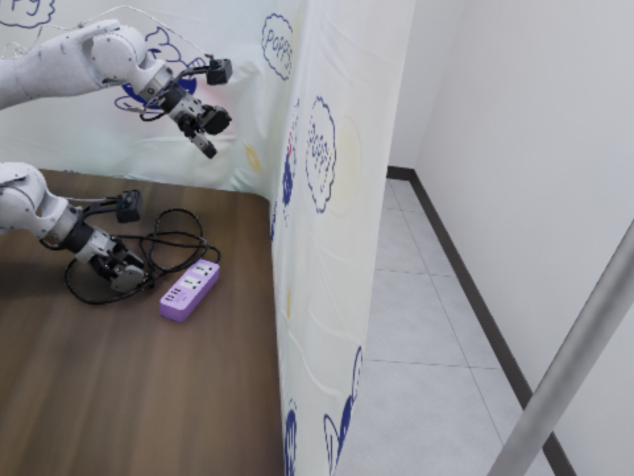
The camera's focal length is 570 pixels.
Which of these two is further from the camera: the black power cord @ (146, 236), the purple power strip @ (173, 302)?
The black power cord

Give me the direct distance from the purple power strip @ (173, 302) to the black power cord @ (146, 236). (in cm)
Roughly 26 centimetres

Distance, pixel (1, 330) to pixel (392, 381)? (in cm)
Roughly 141 centimetres

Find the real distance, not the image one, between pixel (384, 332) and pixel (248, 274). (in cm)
Roughly 120 centimetres

